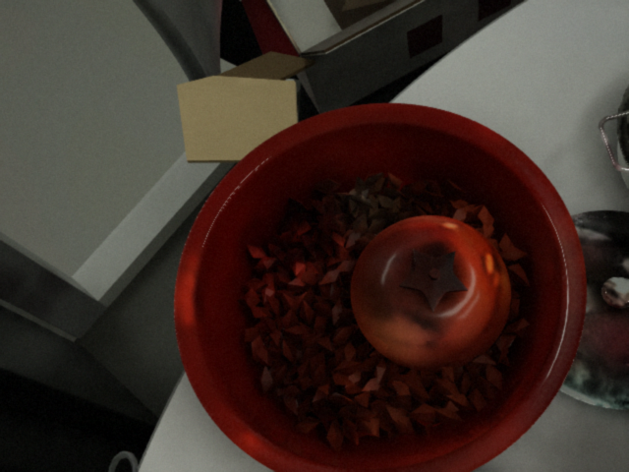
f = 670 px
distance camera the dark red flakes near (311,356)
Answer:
The dark red flakes near (311,356) sits about 28.6 cm away.
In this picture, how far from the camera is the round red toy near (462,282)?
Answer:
Depth: 25.5 cm.
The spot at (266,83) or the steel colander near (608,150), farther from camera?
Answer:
The spot at (266,83) lies farther out.
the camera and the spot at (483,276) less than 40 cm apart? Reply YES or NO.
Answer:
YES.
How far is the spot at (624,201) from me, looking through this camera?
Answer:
Somewhere near 31.4 cm.
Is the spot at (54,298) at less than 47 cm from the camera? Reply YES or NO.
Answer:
NO.
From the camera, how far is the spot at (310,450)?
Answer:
It's roughly 26.1 cm from the lens.
